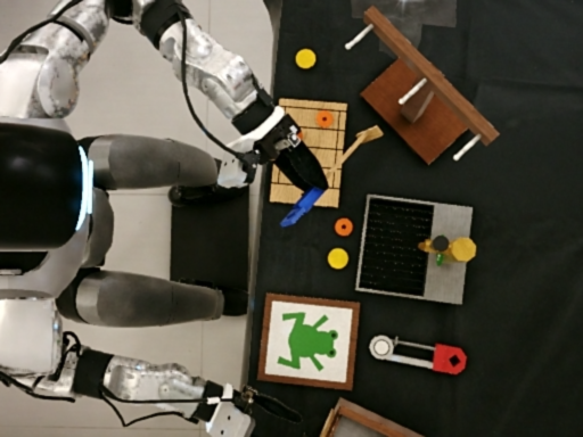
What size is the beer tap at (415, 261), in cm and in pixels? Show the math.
Physical size ≈ 14.4 cm
Edges: (411, 297), (424, 201)
Size in the image = √((424 − 411)² + (297 − 201)²) = 97 px
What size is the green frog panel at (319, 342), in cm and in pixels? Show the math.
Physical size ≈ 14.2 cm
Edges: (261, 336), (356, 346)
Size in the image = √((356 − 261)² + (346 − 336)²) = 96 px
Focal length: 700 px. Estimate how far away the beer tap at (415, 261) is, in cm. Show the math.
Depth = focal length × physical size ÷ size in the image = 700 × 14.4 ÷ 97 = 103.9 cm
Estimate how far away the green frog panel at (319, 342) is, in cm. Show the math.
Depth = focal length × physical size ÷ size in the image = 700 × 14.2 ÷ 96 = 103.5 cm
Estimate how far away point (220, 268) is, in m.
1.819
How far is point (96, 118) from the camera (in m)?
1.874
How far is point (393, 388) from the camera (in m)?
1.042
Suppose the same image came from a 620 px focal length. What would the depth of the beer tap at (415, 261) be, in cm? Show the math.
Depth = focal length × physical size ÷ size in the image = 620 × 14.4 ÷ 97 = 92.0 cm
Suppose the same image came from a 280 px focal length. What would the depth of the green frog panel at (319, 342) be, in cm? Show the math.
Depth = focal length × physical size ÷ size in the image = 280 × 14.2 ÷ 96 = 41.4 cm
